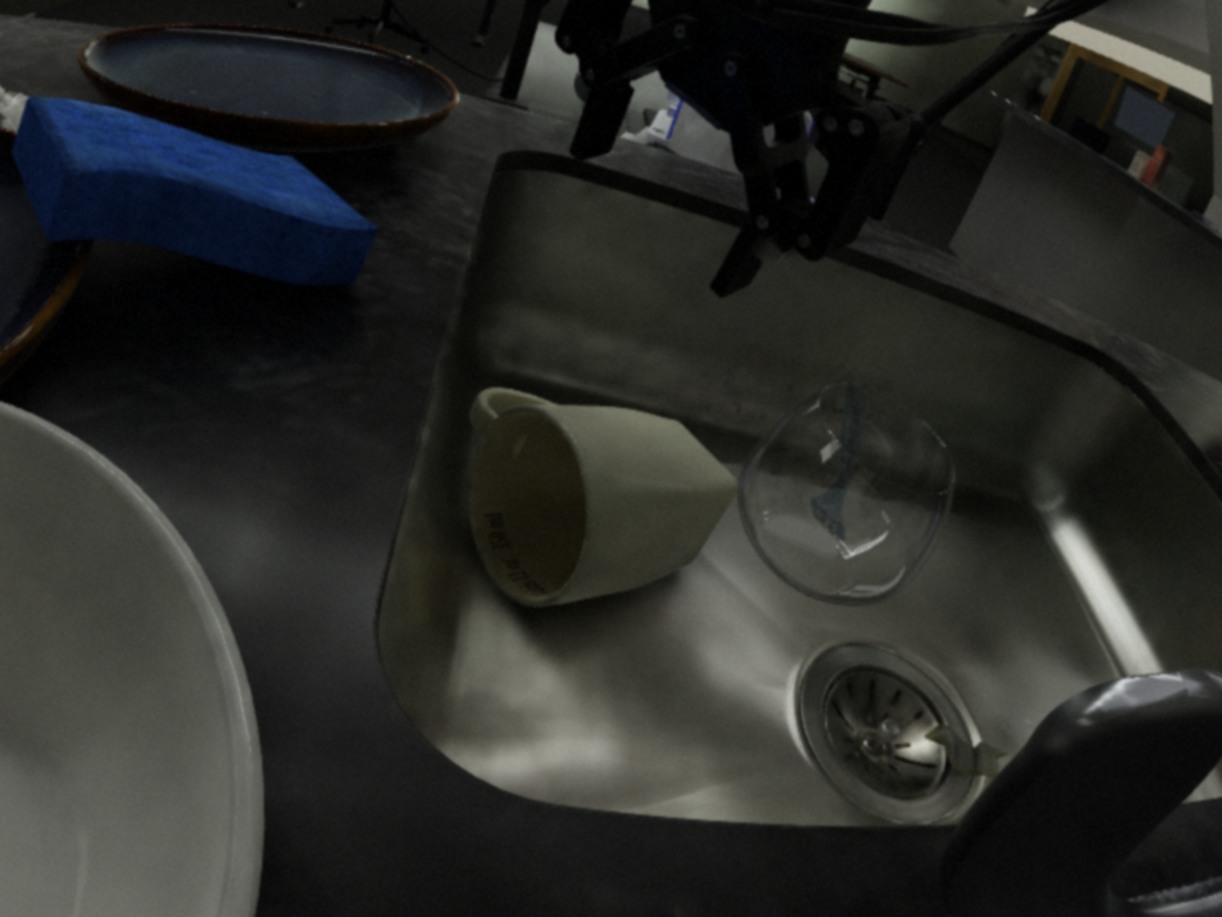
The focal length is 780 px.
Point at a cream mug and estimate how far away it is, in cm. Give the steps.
Pixel: (535, 464)
Edges: (468, 489), (713, 530)
Size in pixels = sqrt((713 - 468)^2 + (530 - 489)^2) = 248 px
Actual size ≈ 12.4 cm
Distance = focal length * actual size / size in pixels = 780 * 12.4 / 248 = 39.0 cm
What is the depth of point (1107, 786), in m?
0.053
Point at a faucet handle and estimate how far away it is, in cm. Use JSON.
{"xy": [1098, 799], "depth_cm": 5.4}
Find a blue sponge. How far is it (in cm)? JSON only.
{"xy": [144, 191], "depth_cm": 20.1}
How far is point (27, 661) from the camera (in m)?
0.114
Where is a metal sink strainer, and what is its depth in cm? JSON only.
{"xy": [861, 712], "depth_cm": 38.0}
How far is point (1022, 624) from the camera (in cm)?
44.4
